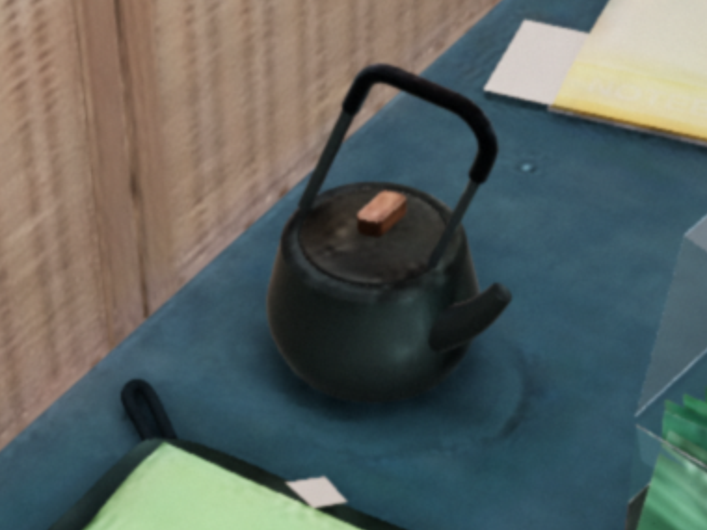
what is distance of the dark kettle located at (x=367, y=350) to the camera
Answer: 0.905 m
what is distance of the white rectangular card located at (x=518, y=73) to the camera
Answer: 1.108 m
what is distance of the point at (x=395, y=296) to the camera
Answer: 0.894 m
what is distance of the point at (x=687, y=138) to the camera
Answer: 1.071 m
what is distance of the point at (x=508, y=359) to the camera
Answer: 0.954 m
